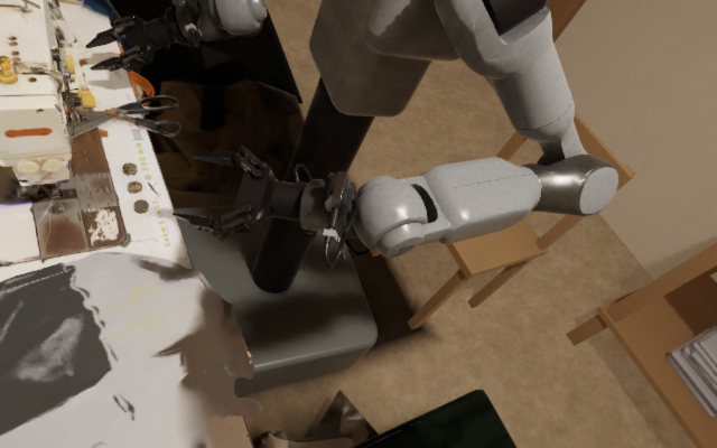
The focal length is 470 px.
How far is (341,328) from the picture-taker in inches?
55.71

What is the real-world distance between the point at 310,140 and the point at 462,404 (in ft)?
2.643

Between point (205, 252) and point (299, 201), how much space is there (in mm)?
900

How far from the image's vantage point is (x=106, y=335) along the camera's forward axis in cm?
67.4

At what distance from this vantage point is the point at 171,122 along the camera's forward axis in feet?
3.174

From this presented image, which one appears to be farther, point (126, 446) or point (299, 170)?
point (299, 170)

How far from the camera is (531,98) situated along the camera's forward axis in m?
0.616

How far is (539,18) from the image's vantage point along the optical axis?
21.73 inches

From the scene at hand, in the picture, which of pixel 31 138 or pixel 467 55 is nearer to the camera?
pixel 467 55

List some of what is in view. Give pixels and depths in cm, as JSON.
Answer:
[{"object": "yellow sewing machine knob", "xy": [8, 78], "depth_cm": 59.0}, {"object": "dark grey scissors", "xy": [139, 122], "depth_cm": 93.1}]

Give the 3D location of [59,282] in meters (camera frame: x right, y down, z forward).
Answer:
(-0.451, 0.089, 0.703)

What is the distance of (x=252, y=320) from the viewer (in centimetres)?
133.0

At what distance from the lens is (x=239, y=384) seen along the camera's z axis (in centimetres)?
129.7

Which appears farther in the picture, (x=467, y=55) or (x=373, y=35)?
(x=373, y=35)

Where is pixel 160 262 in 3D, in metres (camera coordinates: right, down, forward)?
(-0.332, 0.065, 0.783)

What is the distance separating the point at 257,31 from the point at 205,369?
2.080 feet

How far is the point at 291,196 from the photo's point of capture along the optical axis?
1.976 feet

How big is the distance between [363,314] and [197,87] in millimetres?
956
